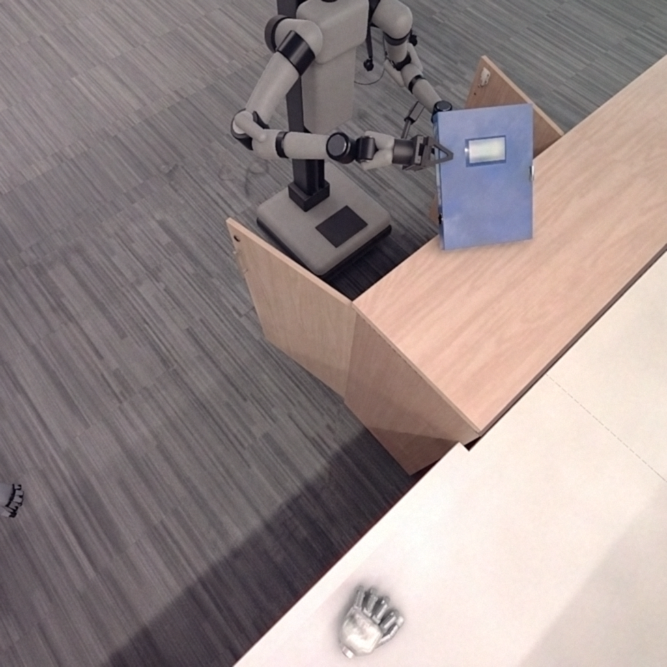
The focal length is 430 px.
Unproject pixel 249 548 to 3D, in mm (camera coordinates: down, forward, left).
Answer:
(811, 1621, 318)

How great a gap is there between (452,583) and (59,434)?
1.633m

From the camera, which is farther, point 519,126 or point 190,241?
point 190,241

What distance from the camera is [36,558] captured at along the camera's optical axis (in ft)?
5.243

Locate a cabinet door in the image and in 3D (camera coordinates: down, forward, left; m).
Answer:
(289, 290), at (-0.125, 1.258, 0.129)

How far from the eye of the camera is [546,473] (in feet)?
3.369

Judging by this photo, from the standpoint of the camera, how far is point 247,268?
53.09 inches

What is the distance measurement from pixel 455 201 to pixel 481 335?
0.331m

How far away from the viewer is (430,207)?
7.495 ft

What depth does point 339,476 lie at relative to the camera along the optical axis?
68.13 inches

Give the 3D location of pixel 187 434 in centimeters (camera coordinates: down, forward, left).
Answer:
(42.1, 178.8, 60.5)

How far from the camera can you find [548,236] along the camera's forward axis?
3.716ft

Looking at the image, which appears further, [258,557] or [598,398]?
[258,557]

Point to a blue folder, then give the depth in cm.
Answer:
(469,213), 105.7 cm

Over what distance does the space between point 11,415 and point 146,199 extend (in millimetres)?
1209

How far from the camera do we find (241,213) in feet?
7.385

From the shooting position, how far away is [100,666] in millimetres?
1471

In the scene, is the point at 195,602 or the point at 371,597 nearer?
the point at 371,597

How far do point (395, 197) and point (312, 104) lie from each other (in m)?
0.983
